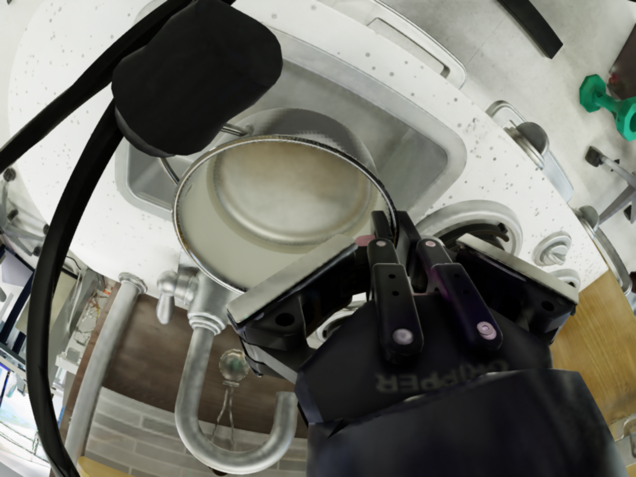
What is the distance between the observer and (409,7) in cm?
49.0

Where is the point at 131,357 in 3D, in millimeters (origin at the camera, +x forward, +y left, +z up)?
(281, 234, -148)

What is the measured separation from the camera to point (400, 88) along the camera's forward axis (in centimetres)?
15.3

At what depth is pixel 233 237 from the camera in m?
0.21

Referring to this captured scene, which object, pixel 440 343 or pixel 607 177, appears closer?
pixel 440 343

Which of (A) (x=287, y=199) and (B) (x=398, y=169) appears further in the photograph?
(B) (x=398, y=169)

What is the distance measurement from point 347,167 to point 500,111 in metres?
0.23

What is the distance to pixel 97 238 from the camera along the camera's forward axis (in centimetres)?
26.6

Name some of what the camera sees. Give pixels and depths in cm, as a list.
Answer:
- tap spout [194,391]: 18.7 cm
- tap lever [166,311]: 25.3 cm
- hob knob [549,258]: 23.1 cm
- curved grey handle [621,265]: 26.8 cm
- round metal utensil [234,363]: 30.0 cm
- desk chair [7,231]: 90.2 cm

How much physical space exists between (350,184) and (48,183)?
0.32 m

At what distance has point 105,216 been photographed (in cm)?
24.0

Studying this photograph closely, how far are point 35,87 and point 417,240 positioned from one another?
1.060 ft

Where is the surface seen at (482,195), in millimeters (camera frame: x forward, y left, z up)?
(204, -135, 36)

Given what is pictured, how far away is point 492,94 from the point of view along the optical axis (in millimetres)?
617

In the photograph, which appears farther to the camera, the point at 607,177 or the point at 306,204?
the point at 607,177

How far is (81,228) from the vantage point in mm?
256

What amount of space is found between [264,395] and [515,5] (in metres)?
0.96

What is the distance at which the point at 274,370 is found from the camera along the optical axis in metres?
0.09
